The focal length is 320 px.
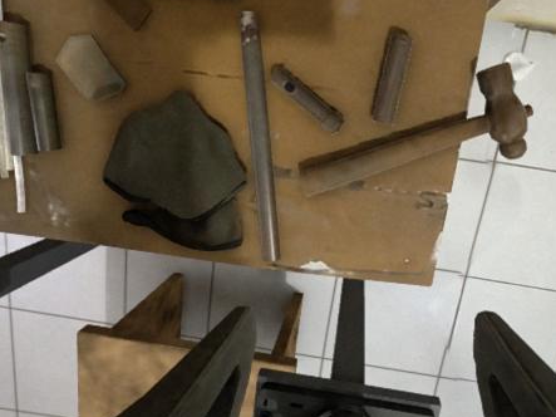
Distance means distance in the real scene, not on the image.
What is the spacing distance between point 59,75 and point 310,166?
0.823ft

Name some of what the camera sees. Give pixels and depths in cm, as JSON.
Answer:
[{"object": "long grey metal rod", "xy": [254, 45], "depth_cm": 28.1}, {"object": "long grey socket", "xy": [14, 87], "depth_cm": 34.1}, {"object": "rusty ball peen hammer", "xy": [508, 116], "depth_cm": 22.0}, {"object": "dark cloth", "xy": [187, 147], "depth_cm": 31.1}]

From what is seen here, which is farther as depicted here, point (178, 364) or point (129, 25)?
point (129, 25)

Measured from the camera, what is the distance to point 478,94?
0.598 meters

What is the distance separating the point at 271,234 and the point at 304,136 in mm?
103

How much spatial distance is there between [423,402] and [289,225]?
0.253 m

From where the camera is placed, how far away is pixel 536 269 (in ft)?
2.234

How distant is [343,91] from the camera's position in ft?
0.907

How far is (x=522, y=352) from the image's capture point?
0.068 metres

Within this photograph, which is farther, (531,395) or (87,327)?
(87,327)

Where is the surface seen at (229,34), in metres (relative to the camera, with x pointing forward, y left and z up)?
(0.289, 0.039, 0.159)

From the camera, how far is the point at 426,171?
0.278 m

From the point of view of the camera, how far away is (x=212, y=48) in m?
0.297

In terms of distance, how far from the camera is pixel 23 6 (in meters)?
0.333

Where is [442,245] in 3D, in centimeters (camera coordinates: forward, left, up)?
(72.7, -41.2, -8.9)

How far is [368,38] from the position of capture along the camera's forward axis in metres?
0.256

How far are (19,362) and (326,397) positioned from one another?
43.44 inches

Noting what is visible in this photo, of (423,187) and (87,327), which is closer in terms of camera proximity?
(423,187)
